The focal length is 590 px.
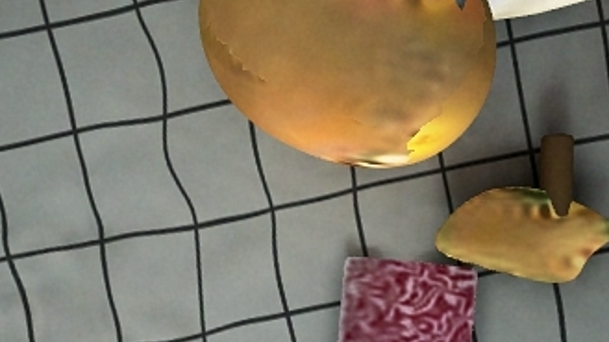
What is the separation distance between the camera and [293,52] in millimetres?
181

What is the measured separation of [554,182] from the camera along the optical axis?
0.755 ft

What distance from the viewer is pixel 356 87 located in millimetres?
179

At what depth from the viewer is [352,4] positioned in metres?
0.173

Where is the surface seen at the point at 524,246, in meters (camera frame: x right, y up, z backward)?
(0.089, -0.030, -0.229)

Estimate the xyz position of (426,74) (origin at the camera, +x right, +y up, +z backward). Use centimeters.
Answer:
(3.7, 2.8, -17.5)

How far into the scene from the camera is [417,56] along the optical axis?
0.173 metres

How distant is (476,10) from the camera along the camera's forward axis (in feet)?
0.596

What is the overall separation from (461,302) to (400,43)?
0.117m

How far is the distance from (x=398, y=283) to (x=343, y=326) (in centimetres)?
3.0

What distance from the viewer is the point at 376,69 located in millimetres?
175

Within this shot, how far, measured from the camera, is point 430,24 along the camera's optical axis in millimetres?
173

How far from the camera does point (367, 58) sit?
0.572ft

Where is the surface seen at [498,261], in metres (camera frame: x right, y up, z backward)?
(0.079, -0.036, -0.230)
